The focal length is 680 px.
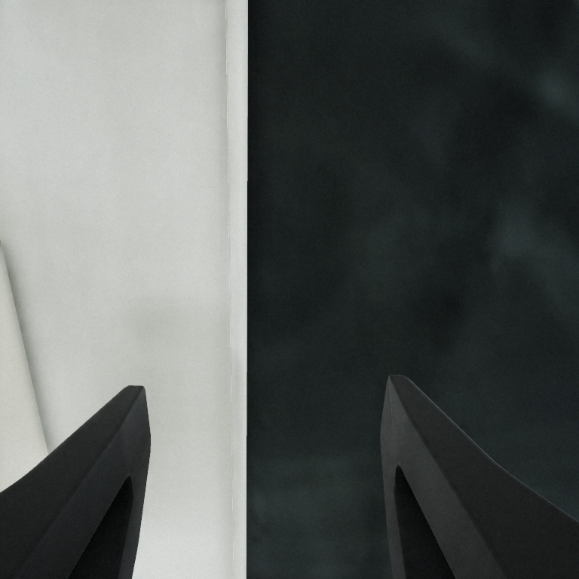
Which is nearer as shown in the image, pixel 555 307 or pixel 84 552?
pixel 84 552

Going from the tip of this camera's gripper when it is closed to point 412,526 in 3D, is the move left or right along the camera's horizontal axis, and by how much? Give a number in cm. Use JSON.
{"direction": "right", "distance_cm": 2.2}

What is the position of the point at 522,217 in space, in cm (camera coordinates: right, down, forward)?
(5.3, -1.6, 15.4)

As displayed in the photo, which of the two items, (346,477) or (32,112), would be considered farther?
(346,477)

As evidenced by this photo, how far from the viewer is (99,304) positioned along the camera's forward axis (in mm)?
164

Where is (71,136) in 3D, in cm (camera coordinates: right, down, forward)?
(-4.5, -3.2, 14.0)

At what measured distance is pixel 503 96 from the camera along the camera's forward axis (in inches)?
5.47

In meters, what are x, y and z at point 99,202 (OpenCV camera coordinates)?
(-0.042, -0.019, 0.149)

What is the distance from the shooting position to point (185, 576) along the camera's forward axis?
0.730 ft

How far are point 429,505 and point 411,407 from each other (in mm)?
16

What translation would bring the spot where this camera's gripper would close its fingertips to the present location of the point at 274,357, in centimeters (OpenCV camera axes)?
(0.0, -0.3, 6.0)

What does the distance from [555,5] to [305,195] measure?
62 mm

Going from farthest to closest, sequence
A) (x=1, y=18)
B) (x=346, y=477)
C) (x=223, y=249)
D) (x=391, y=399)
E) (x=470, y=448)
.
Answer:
(x=346, y=477)
(x=223, y=249)
(x=1, y=18)
(x=391, y=399)
(x=470, y=448)

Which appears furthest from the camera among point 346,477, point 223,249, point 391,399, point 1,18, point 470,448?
point 346,477

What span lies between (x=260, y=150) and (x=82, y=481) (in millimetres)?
85

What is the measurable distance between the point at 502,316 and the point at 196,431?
8.7 centimetres

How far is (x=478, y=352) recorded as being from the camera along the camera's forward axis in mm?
175

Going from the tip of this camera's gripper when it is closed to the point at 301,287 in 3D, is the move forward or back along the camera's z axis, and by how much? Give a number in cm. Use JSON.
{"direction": "forward", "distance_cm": 4.8}

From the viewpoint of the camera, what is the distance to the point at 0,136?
0.140 m

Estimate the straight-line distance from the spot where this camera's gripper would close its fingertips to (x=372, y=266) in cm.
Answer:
5.7

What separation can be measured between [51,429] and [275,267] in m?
0.080

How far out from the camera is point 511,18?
131mm

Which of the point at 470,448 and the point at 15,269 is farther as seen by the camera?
the point at 15,269

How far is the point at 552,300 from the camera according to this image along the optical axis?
0.548 feet

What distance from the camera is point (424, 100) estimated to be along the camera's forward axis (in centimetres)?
13.9

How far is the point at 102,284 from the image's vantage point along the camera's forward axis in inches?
6.32

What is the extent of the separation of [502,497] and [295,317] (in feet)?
0.328
